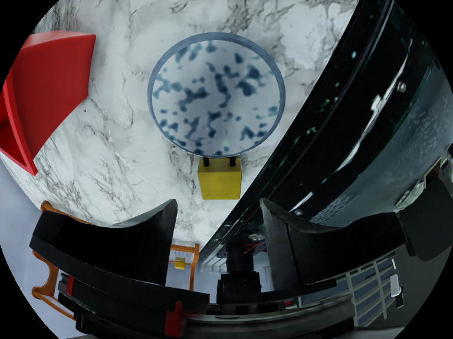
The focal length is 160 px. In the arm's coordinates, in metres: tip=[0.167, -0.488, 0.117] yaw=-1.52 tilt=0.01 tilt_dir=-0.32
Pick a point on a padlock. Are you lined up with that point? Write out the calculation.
Padlock: at (226, 180)
Spot straight below the gripper: (220, 174)
Error right in the image ~ 0.006 m
Error up in the image ~ -0.008 m
Image right, in the arm's axes = (cos(yaw), sin(yaw)) = (cos(-1.52), sin(-1.52)) = (0.051, -0.999)
Image up, in the arm's axes = (-sin(yaw), cos(yaw)) = (0.999, 0.051)
Move = error right * image right + error up * image up = 0.006 * (0.051, -0.999) + (-0.008) * (0.999, 0.051) = (-0.008, -0.006) m
New position = tip + move = (0.167, -0.488) + (-0.008, -0.006) = (0.159, -0.494) m
Length of the move = sqrt((-0.008)**2 + (-0.006)**2) = 0.010 m
Lined up (within 0.02 m)? 0.010 < 0.02, so yes
